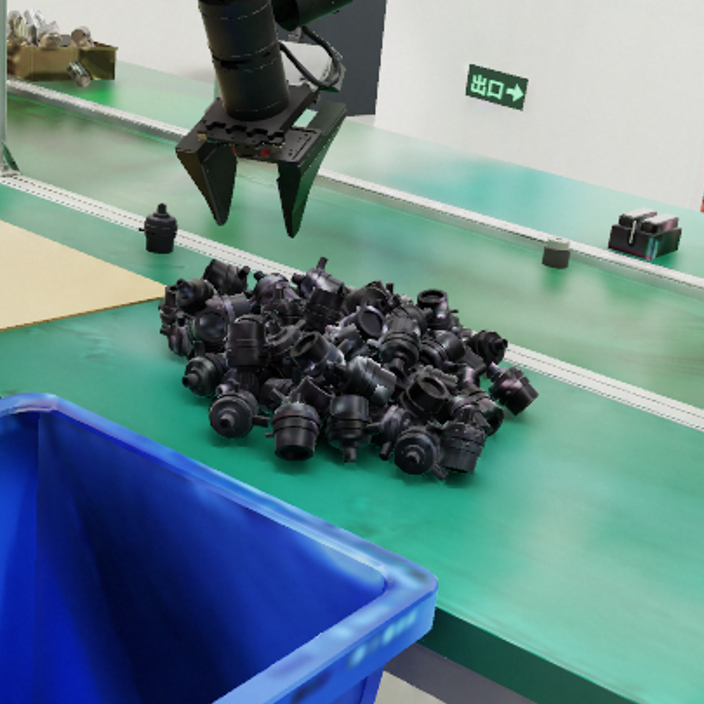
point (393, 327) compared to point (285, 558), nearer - Point (285, 558).
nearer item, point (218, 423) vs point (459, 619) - Point (459, 619).
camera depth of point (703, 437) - 96.1 centimeters.
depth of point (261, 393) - 89.4 centimeters.
